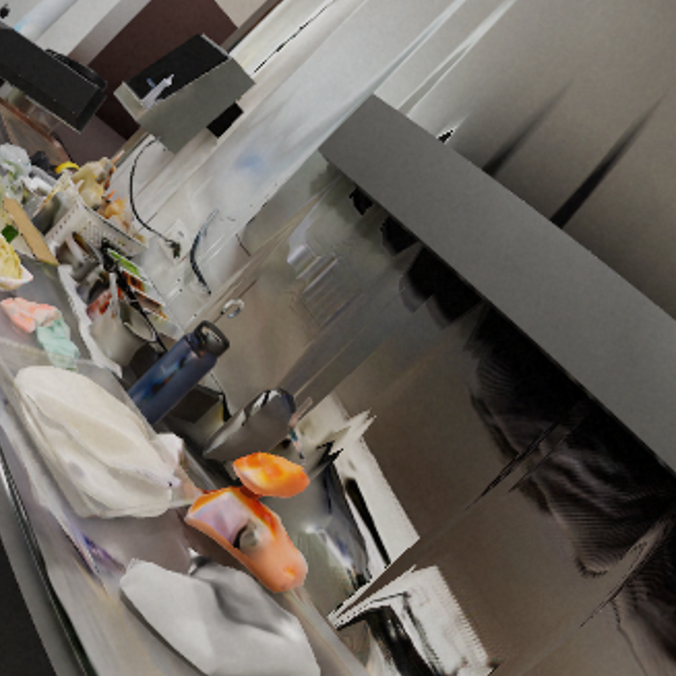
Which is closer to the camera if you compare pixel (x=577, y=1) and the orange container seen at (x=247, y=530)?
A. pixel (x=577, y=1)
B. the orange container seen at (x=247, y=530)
B
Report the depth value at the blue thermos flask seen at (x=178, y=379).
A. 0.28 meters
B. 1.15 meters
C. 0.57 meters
B
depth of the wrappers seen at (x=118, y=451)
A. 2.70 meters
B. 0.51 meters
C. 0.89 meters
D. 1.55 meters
C
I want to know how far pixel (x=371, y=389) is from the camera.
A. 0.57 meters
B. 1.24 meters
B
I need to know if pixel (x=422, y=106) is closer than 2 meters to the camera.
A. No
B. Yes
B
